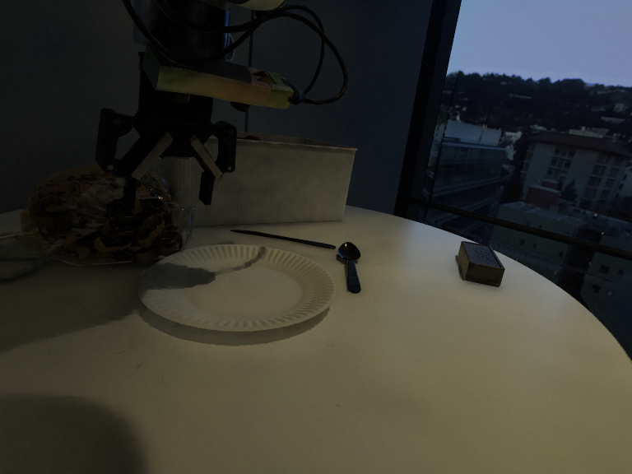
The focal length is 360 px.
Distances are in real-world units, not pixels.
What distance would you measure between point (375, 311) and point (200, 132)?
0.947ft

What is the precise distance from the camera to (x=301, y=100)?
1.241ft

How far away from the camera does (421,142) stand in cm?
201.2

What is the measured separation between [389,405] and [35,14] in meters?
1.056

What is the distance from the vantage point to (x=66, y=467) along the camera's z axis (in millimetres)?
205

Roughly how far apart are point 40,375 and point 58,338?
4.9cm

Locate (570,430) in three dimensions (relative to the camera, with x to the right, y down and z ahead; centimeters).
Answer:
(19.5, 14.8, 27.7)

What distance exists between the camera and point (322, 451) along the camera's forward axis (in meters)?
0.234

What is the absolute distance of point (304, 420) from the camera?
10.13 inches

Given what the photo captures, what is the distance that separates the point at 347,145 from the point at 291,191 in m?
0.968

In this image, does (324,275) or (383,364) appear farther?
(324,275)

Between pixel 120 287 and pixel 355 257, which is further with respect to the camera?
pixel 355 257

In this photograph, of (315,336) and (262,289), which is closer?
(315,336)

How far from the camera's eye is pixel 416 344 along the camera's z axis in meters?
0.367

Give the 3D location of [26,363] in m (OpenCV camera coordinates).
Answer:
(-0.223, 0.097, 0.279)

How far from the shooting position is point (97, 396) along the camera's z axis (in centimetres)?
25.6

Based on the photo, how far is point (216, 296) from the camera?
410 mm
